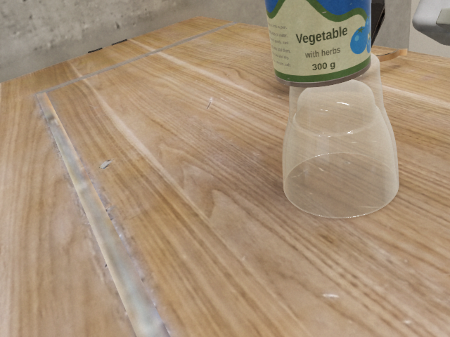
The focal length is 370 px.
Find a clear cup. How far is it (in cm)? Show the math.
Location: (338, 166)
Edges: (282, 151), (392, 129)
Size in pixels = √((392 - 282)² + (151 - 129)²) = 112 px
Physical size ≈ 8.0 cm
Distance = focal length · physical size / size in pixels = 370 · 8.0 / 112 = 26.4 cm
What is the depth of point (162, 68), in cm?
72.1
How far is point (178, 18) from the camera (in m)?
1.066
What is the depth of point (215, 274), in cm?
26.6
